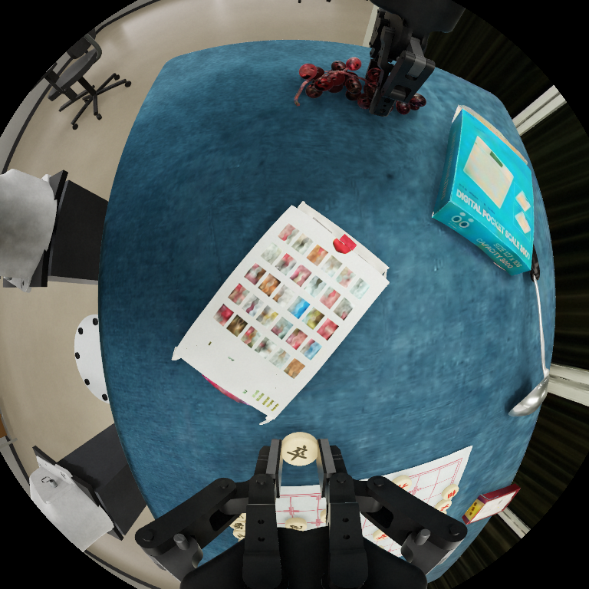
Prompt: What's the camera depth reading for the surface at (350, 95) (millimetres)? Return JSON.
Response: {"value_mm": 175}

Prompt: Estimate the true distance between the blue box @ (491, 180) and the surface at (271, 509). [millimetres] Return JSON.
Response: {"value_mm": 308}

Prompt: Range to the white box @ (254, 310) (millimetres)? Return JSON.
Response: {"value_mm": 163}

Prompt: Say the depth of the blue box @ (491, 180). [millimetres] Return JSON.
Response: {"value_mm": 154}

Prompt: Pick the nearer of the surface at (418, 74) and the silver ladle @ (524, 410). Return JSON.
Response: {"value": "surface at (418, 74)"}

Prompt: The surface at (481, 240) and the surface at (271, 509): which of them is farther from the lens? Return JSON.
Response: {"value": "surface at (481, 240)"}

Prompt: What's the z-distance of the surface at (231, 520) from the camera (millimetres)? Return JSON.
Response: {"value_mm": 72}

